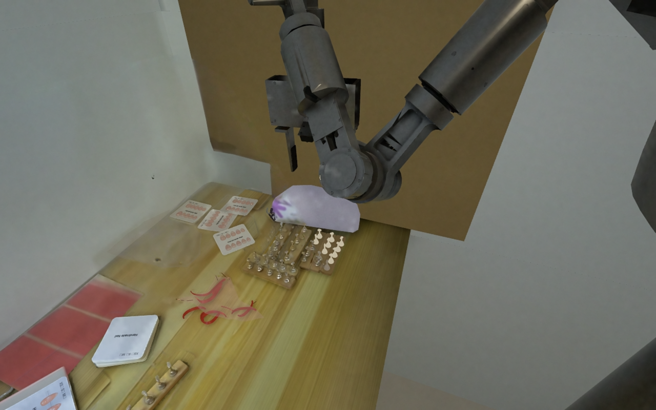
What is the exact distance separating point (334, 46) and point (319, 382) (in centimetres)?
56.3

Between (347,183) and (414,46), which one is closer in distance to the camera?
(347,183)

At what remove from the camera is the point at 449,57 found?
0.35 m

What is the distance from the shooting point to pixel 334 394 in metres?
0.44

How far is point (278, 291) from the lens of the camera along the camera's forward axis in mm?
585

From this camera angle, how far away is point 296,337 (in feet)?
1.68

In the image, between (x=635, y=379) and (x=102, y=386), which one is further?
(x=102, y=386)

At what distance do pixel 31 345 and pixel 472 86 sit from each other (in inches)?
29.66

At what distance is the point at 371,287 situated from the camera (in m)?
0.59

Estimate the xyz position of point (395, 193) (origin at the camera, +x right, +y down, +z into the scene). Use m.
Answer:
(0.107, -0.018, 0.485)

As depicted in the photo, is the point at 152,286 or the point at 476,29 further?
the point at 152,286

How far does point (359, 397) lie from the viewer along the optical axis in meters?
0.44

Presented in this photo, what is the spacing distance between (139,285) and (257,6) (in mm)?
573

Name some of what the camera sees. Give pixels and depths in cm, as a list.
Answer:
- clear plastic bag [180,239]: 68.4 cm
- red sheet [53,334]: 51.0 cm
- white nail card [214,218]: 74.8 cm
- wooden nail stand [142,406]: 42.1 cm

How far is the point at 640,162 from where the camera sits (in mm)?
160

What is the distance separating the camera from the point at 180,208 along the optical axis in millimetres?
781

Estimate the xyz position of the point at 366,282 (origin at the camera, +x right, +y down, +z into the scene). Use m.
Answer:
(0.077, 0.154, 0.604)

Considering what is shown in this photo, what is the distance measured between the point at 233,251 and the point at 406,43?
52.7cm
